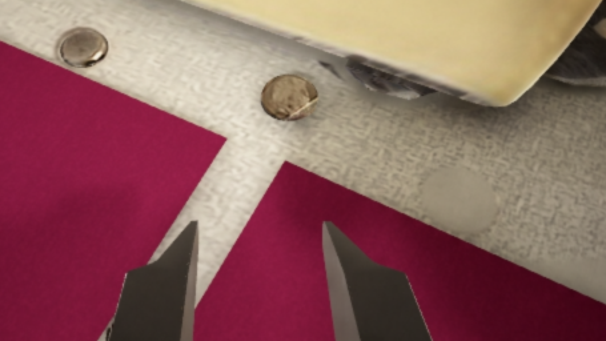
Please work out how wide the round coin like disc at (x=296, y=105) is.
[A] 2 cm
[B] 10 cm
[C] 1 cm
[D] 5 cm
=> [A]
